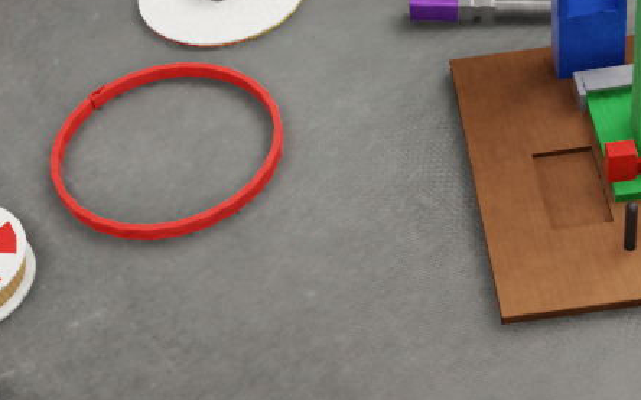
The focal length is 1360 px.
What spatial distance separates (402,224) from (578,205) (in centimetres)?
8.8

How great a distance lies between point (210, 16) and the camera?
0.811m

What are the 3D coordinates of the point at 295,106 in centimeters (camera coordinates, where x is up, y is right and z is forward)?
(5.2, -1.4, 75.5)

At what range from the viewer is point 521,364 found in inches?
24.48

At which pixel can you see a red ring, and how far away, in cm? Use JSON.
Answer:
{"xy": [246, 198], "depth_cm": 70.6}

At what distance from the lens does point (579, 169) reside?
2.265ft

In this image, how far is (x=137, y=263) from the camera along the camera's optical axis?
69.2cm

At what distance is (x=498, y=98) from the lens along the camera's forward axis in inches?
28.62

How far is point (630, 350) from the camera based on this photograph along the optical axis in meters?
0.619

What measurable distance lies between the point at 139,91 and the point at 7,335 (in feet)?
0.570

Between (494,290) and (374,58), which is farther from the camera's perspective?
(374,58)

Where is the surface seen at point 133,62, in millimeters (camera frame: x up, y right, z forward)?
(81, -110, 798)

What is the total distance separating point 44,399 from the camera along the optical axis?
2.112ft

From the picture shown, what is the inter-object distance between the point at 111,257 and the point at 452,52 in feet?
0.737

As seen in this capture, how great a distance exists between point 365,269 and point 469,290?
53 mm

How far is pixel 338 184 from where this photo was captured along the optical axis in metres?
0.712

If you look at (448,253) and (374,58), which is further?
(374,58)
